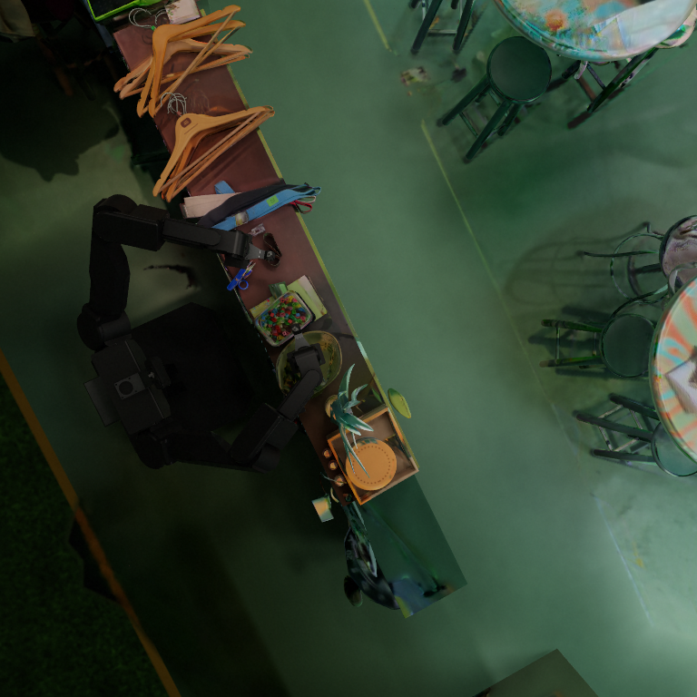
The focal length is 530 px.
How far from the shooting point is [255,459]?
54.75 inches

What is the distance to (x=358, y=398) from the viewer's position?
70.91 inches

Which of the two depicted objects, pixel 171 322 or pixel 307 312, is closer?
pixel 307 312

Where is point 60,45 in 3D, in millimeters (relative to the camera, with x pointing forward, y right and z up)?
(2340, -1273, 1337)

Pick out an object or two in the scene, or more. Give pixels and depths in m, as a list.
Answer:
- dark grey fabric belt (242, 201): 1.722 m
- cream fabric belt (193, 205): 1.725 m
- wooden hanger (188, 123): 1.678 m

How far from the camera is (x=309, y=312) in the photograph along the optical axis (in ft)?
5.612

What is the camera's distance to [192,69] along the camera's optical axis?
67.22 inches

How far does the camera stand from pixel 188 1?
171.8 centimetres

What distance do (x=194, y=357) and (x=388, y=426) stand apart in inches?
46.90

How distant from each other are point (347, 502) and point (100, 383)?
88.9 centimetres

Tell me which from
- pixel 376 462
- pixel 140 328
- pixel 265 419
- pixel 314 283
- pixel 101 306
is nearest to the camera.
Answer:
pixel 265 419

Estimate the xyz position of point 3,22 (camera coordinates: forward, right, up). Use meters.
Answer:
(1.942, -1.266, 1.196)

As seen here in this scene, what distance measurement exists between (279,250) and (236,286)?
0.620 ft

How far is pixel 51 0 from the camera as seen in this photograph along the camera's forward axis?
196.6cm

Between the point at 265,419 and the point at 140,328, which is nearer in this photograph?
the point at 265,419

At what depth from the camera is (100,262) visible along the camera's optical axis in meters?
1.443

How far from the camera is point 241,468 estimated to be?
56.72 inches

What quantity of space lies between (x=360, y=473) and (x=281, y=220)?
34.11 inches
